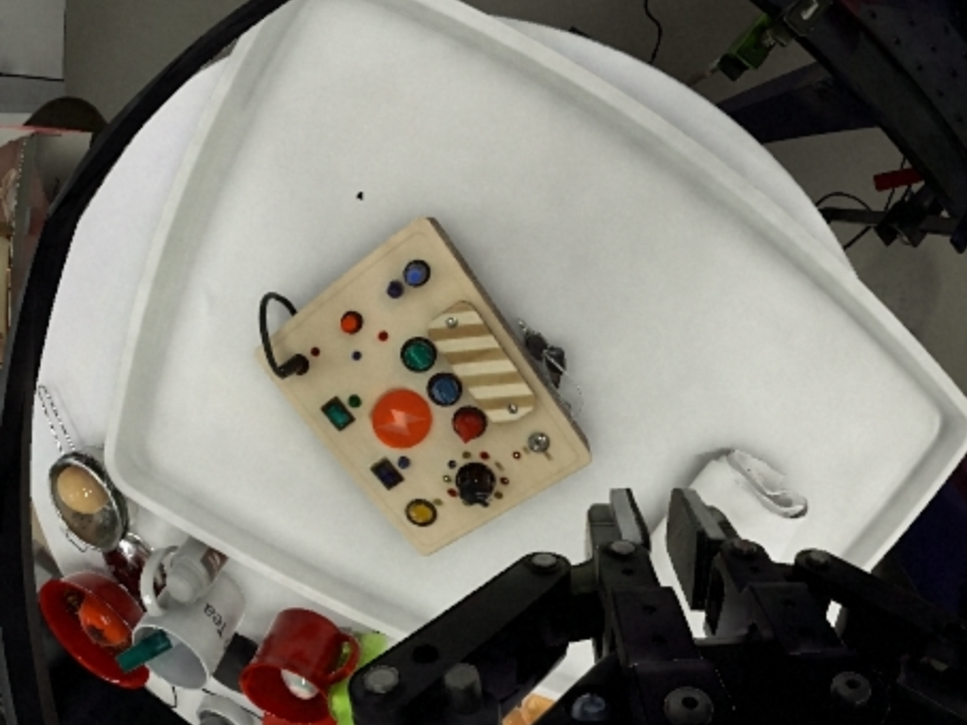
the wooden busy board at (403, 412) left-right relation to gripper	left
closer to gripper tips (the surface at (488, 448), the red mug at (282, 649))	the surface at (488, 448)
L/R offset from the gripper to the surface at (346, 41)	16.3 centimeters to the left
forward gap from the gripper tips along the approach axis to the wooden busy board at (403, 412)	18.3 centimeters
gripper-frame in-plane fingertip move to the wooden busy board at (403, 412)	12.7 centimeters to the left, then 1.4 centimeters down
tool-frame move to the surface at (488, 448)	7.2 centimeters to the left, then 4.1 centimeters down, then 18.8 centimeters forward
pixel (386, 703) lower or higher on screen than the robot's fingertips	lower
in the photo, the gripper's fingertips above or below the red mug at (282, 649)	above
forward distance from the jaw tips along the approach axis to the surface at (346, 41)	18.1 centimeters
